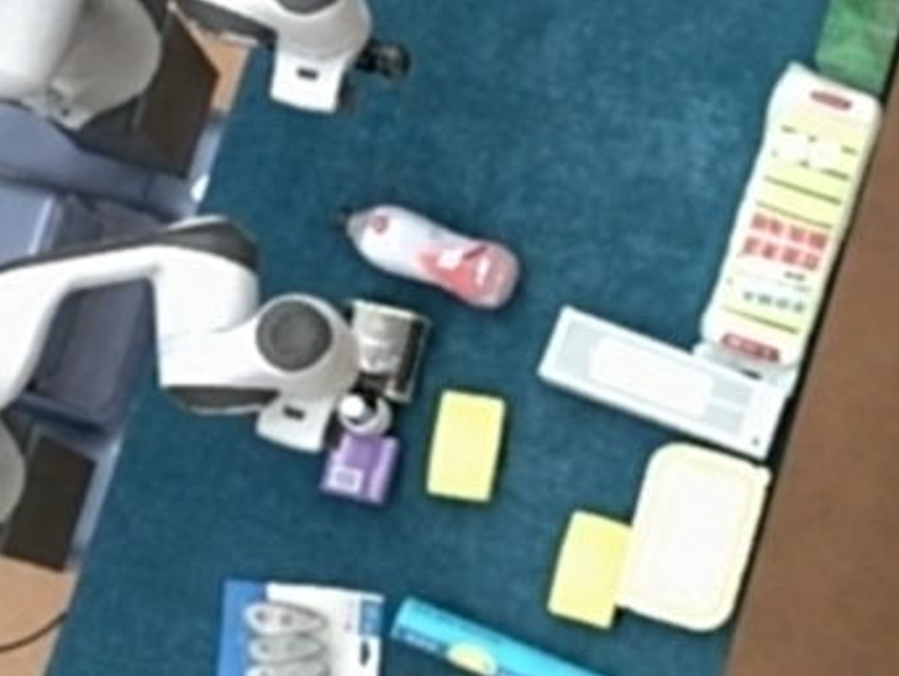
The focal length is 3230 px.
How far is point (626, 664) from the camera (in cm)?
351.6
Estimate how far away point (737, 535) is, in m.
3.48
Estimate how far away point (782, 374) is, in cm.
353.5
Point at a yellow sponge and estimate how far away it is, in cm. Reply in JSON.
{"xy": [471, 416], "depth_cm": 354.1}
